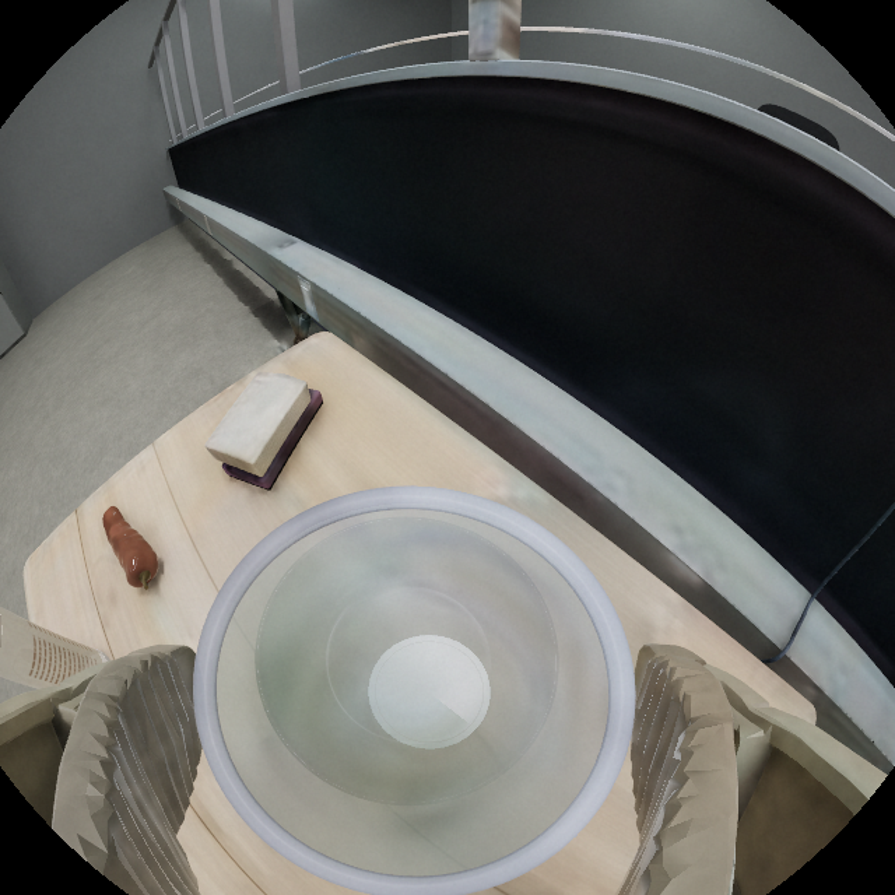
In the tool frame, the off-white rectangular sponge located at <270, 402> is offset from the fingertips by 18 cm left, 14 cm up and 27 cm forward.
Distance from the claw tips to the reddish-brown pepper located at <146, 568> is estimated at 34 cm.
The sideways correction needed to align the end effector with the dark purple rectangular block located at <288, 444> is 16 cm left.
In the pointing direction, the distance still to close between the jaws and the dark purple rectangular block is 28 cm.
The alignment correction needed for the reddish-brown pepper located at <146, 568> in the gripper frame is 28 cm left and 3 cm down.
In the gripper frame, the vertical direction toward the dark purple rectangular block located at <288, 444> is up.
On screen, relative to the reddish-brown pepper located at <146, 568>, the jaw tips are lower.
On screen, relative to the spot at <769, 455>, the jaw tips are lower.
